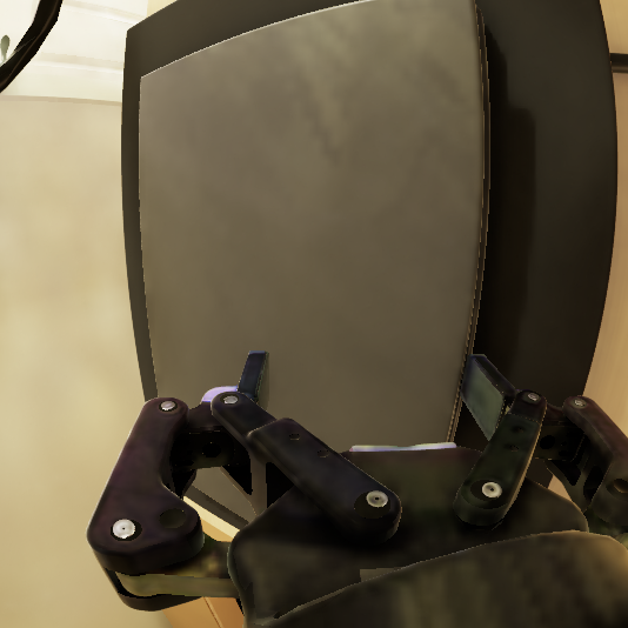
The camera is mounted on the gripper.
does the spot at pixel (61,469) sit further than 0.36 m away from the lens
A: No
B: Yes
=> B
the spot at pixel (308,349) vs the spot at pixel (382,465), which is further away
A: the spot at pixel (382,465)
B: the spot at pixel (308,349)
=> B
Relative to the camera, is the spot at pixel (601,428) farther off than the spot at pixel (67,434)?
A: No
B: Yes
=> A
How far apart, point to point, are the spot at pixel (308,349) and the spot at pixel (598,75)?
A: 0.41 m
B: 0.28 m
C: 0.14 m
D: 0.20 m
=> D
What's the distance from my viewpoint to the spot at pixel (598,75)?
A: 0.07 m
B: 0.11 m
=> B
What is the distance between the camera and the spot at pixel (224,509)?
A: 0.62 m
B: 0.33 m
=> B
